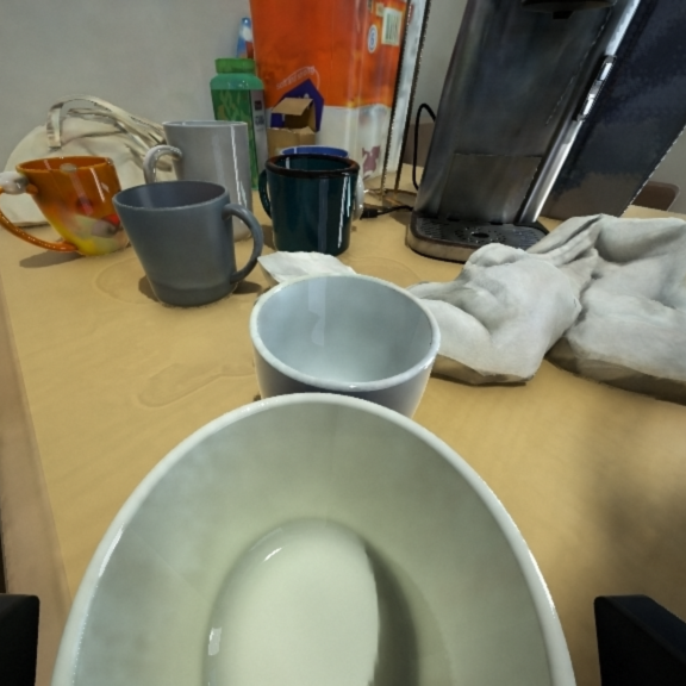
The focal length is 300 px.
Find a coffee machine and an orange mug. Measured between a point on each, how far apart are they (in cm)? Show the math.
Coffee machine: at (484, 162), depth ≈ 36.7 cm
Orange mug: at (92, 180), depth ≈ 30.6 cm
Difference across the image ≈ 43.5 cm
Depth difference = 36.7 - 30.6 = 6.1 cm
Distance = √(difference across the image² + depth difference²) = √(43.5² + 6.1²) = 43.9 cm
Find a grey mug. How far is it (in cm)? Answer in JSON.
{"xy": [199, 220], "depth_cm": 22.9}
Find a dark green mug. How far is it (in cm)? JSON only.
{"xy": [298, 192], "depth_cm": 30.5}
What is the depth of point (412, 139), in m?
0.884
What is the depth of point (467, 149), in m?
0.364
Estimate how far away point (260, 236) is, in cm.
25.3
